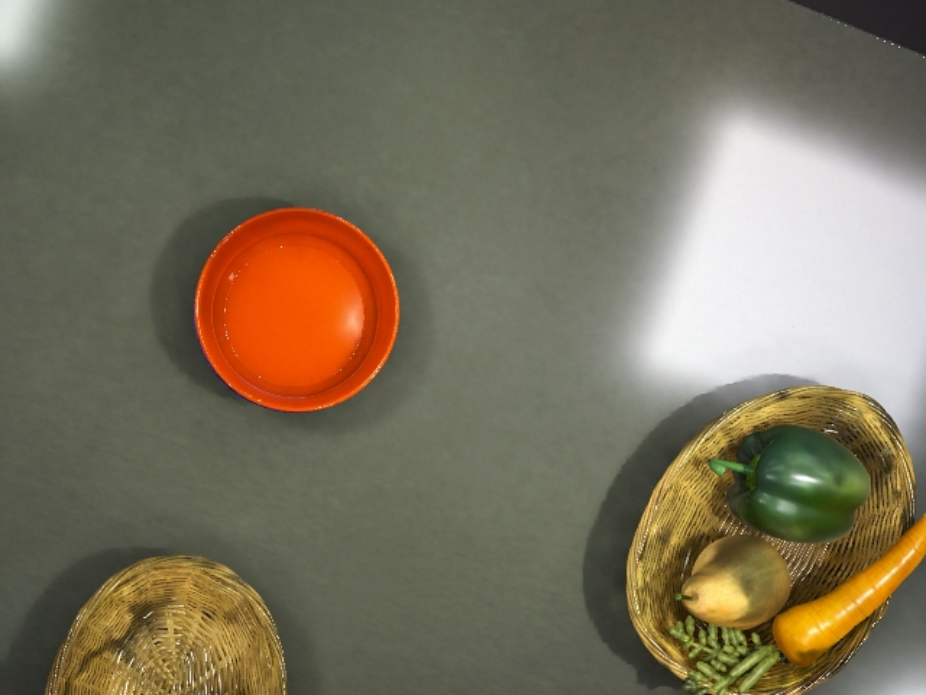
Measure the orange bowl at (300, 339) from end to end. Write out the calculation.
Real size ≈ 13.9 cm
Endpoints: (297, 207), (297, 410)
Size in pixels = 410 - 207 = 203 px
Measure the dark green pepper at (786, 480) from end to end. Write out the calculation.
Real size ≈ 9.1 cm
Endpoints: (736, 455), (854, 514)
Size in pixels = √((854 - 736)² + (514 - 455)²) = 132 px
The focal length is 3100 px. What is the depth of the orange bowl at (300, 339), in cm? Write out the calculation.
Distance = focal length · real size / size in pixels = 3100 · 13.9 / 203 = 212.3 cm
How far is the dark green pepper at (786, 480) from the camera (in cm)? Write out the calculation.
Distance = focal length · real size / size in pixels = 3100 · 9.1 / 132 = 213.7 cm
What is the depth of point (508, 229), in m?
2.175
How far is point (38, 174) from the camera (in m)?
2.157
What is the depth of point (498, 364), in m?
2.165
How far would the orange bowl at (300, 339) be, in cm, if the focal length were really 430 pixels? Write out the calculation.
Distance = focal length · real size / size in pixels = 430 · 13.9 / 203 = 29.4 cm
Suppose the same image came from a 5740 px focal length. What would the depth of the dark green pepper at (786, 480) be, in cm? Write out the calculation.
Distance = focal length · real size / size in pixels = 5740 · 9.1 / 132 = 395.7 cm
